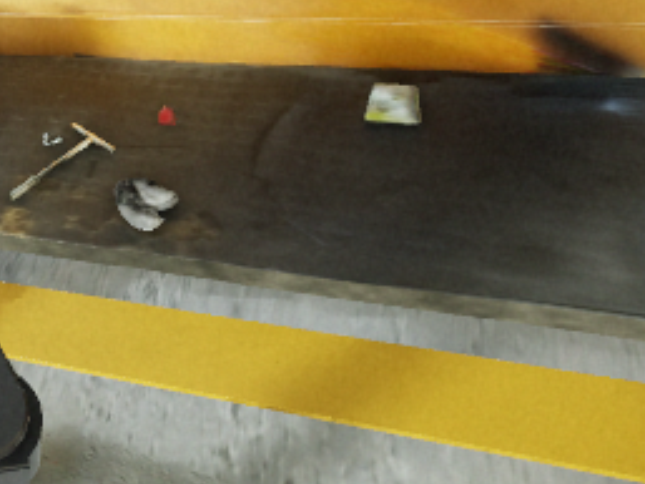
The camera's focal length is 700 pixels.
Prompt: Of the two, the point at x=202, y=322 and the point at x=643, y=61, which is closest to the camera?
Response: The point at x=643, y=61 is closer.

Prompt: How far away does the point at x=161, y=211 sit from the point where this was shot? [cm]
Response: Approximately 98 cm.

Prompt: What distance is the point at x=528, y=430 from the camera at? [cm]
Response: That's 167 cm.

